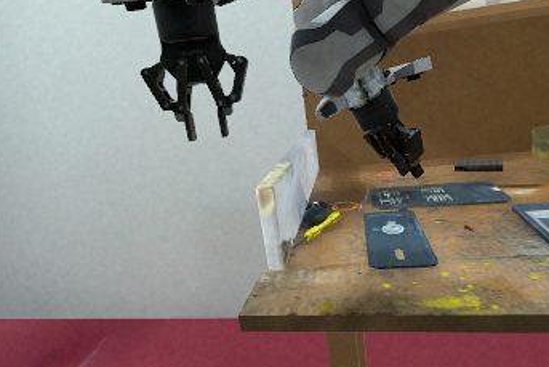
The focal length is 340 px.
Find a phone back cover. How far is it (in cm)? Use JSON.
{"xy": [418, 247], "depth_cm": 42.9}
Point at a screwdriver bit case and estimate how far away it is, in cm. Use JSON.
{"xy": [480, 189], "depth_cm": 58.8}
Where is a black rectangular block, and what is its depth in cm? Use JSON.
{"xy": [485, 167], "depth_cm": 69.6}
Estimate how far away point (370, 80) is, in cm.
52.8
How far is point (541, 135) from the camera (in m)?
0.715
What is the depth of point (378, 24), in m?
0.322
